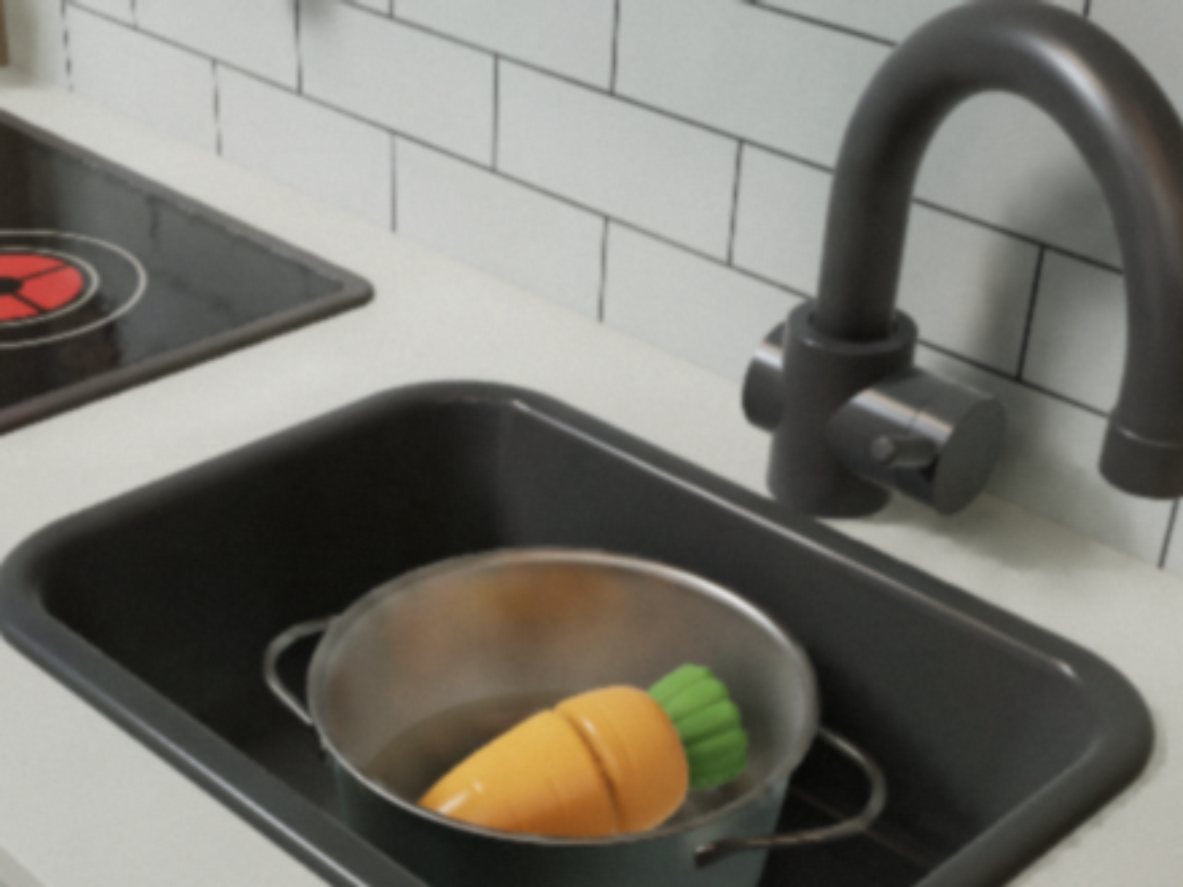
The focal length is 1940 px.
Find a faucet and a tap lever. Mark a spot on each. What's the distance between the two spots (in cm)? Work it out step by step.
Faucet: at (1009, 47), depth ~ 39.9 cm
Tap lever: at (934, 447), depth ~ 46.9 cm
Difference in the image plane ~ 7.5 cm
Depth difference = 46.9 - 39.9 = 7.0 cm
Total distance = sqrt(difference in the image plane**2 + depth difference**2) = sqrt(7.5**2 + 7.0**2) = 10.3 cm
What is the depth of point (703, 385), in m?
0.57
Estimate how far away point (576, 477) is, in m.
0.54
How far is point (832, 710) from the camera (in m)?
0.49
